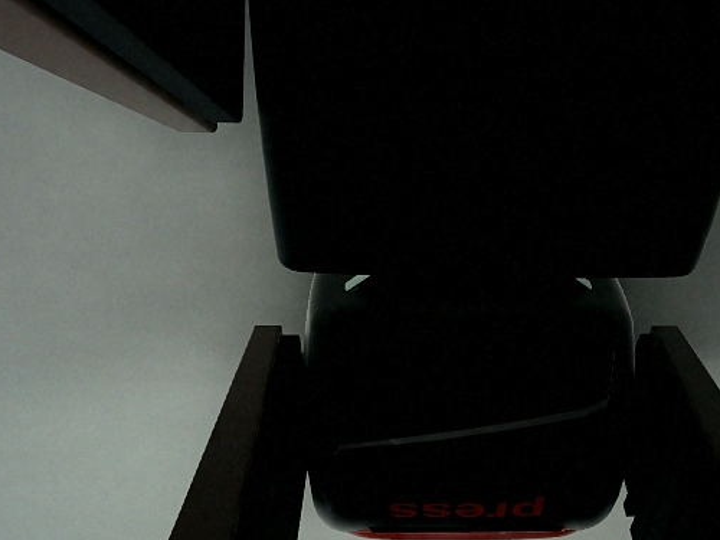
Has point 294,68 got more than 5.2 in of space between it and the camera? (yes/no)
No
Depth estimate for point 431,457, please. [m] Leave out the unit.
0.090
